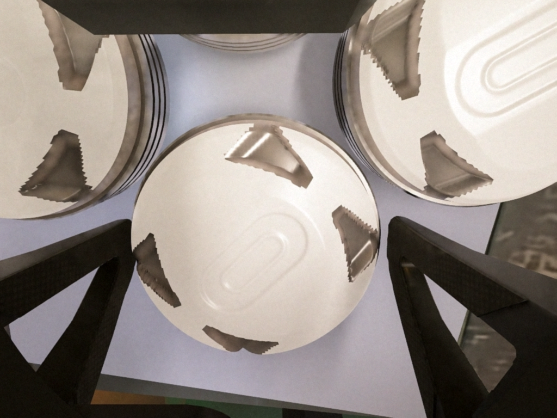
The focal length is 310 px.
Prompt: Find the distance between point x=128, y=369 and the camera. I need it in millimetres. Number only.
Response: 154

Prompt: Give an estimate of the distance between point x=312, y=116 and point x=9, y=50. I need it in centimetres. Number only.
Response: 9.0

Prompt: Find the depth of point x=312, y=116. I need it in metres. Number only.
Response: 0.122

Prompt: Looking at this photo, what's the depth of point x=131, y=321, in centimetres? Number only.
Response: 14.6

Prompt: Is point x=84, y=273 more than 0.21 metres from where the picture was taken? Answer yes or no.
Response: No.

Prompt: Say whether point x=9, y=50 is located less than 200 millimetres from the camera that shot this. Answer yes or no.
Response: Yes.

